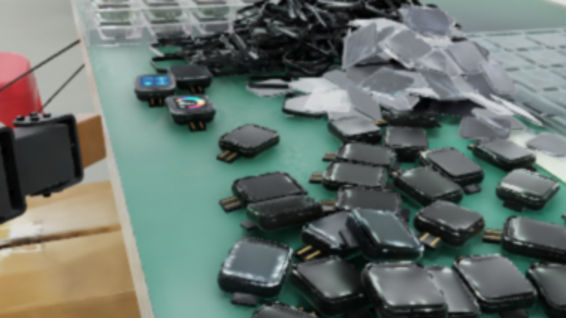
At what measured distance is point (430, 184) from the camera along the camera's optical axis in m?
0.43

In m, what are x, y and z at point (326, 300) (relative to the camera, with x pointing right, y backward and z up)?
(0.021, -0.316, -0.068)

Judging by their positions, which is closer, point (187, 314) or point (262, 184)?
point (187, 314)

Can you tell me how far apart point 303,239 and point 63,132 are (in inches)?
5.54

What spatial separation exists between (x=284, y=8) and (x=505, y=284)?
18.40 inches

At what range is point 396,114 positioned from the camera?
1.735ft

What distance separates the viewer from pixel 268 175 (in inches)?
17.48

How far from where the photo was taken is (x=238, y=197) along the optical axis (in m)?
0.42

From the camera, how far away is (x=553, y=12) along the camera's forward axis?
99.9 cm

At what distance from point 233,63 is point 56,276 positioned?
42.5 cm

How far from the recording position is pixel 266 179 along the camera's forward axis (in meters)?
0.44

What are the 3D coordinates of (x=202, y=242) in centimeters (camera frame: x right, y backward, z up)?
(-4.7, -38.7, -4.9)

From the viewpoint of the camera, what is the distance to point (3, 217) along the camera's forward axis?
299 mm

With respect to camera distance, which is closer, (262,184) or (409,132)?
(262,184)

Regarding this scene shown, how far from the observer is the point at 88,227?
995 mm

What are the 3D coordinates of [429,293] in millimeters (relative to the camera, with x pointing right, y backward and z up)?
(69, -309, -64)

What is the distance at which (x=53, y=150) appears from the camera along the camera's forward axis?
324mm

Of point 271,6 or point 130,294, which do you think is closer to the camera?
point 271,6

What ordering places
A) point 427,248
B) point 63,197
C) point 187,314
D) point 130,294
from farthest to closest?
point 63,197 > point 130,294 > point 427,248 > point 187,314

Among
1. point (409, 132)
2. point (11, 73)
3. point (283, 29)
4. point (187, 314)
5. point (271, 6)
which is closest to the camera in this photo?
point (187, 314)

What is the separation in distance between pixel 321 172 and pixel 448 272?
146mm

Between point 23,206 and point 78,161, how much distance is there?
0.04 metres
